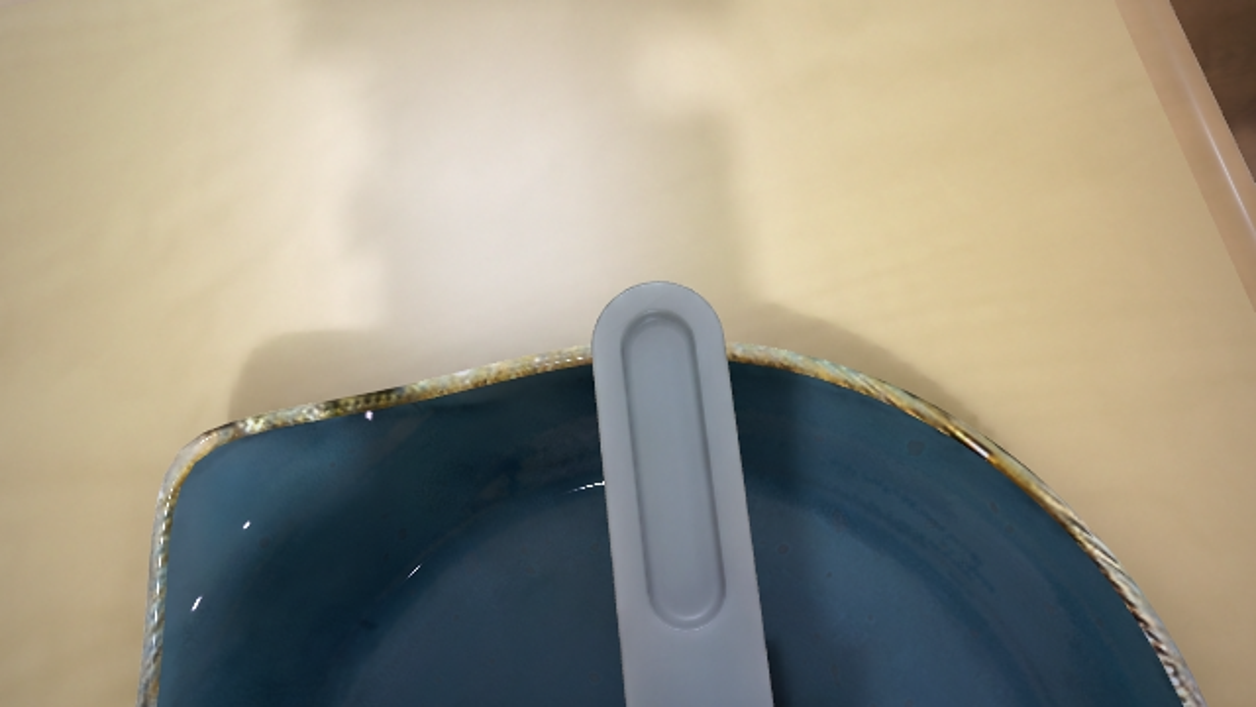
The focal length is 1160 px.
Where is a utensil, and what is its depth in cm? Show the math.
Location: (693, 656)
Edge pixels: (606, 504), (745, 490)
Size in pixels = √((745 − 606)² + (504 − 490)²) = 140 px
True size ≈ 1.9 cm
Depth = focal length × true size / size in pixels = 1160 × 1.9 / 140 = 15.7 cm
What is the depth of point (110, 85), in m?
0.28
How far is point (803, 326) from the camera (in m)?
0.25
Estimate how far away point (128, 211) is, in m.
0.27
